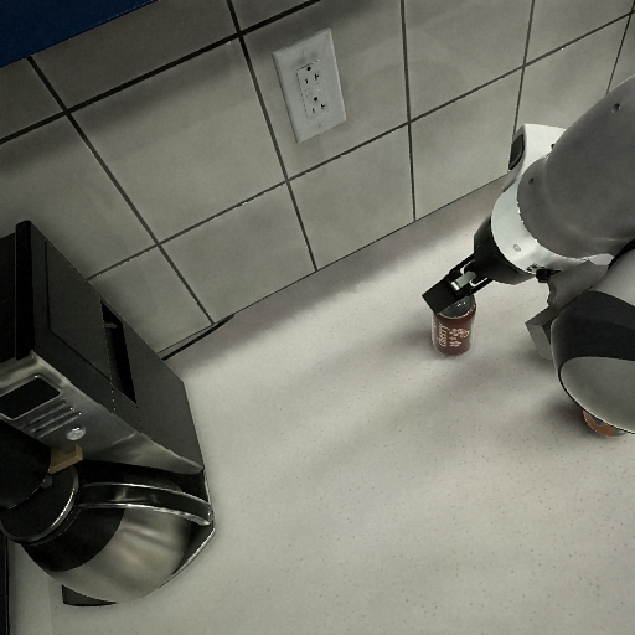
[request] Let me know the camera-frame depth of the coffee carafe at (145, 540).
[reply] 52.7 cm.
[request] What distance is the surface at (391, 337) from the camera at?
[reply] 72.9 cm.
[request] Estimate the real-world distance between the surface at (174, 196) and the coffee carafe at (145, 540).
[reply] 41.6 cm.
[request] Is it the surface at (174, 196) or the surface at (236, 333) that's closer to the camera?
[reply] The surface at (174, 196).
